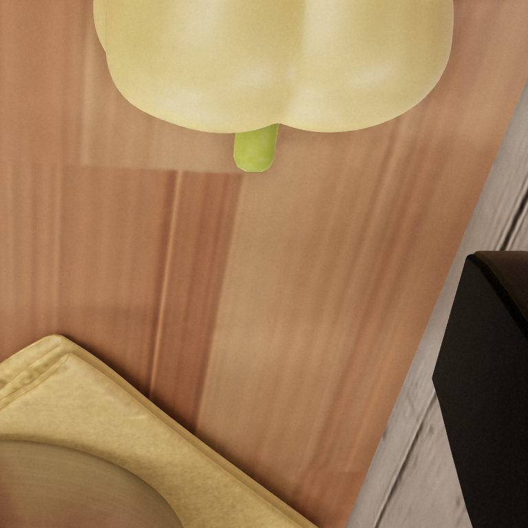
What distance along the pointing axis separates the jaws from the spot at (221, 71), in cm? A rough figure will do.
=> 2 cm
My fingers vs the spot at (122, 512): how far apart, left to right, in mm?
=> left 14 mm
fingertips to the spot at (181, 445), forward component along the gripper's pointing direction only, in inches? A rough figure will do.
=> 2 in
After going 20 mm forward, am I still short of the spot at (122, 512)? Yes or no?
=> yes
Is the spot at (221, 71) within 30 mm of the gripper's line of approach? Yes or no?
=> yes
